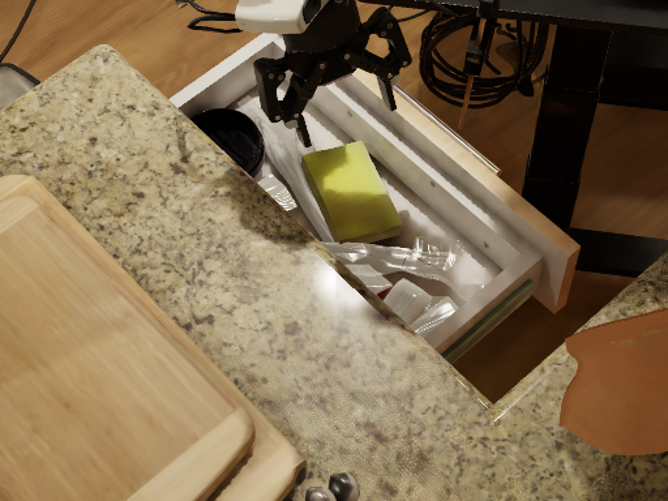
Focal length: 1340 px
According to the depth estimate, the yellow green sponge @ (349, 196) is 1.40 metres from the camera.
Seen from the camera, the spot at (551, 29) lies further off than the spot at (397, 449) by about 1.33 metres.
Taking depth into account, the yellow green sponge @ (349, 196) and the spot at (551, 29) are 1.20 metres apart.
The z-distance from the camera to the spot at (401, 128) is 1.41 metres.
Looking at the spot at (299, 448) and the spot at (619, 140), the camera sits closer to the spot at (299, 448).
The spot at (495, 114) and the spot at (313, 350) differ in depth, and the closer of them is the spot at (313, 350).
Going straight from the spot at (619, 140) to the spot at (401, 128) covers 1.03 metres.
